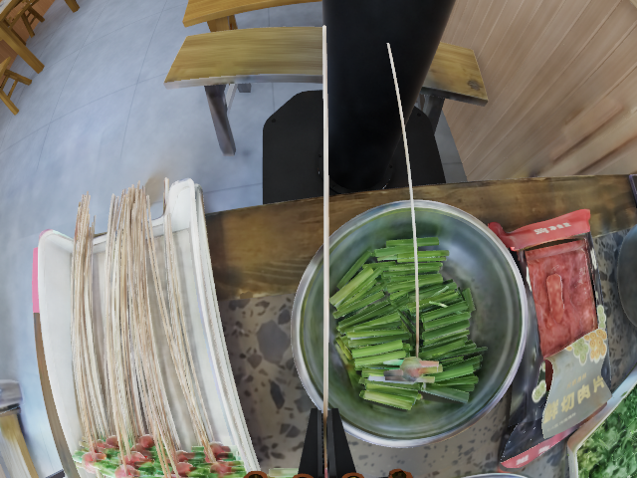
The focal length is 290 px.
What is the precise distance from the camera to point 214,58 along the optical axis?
79.3 centimetres

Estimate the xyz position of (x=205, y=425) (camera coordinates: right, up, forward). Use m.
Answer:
(-0.120, -0.198, 0.251)

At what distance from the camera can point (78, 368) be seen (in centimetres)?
20.9

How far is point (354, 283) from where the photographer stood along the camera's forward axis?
0.273m

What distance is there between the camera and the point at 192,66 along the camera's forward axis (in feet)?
2.591

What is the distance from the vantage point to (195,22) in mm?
889

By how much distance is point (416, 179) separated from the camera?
0.700 meters

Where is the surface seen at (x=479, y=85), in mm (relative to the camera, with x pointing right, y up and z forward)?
(516, 493, 752)

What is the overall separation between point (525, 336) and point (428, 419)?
0.122 metres

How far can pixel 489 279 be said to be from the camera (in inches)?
10.34

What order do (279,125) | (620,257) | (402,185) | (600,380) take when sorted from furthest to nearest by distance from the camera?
1. (279,125)
2. (402,185)
3. (620,257)
4. (600,380)

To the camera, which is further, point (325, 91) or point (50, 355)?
point (50, 355)

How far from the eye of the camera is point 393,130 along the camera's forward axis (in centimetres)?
44.9

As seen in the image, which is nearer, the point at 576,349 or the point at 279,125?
the point at 576,349

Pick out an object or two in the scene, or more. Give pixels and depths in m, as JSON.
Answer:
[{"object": "green vegetable stick", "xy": [398, 344], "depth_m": 0.254}]

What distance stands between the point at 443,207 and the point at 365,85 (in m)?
0.196

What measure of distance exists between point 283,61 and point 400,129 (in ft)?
1.754

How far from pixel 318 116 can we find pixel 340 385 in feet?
2.247
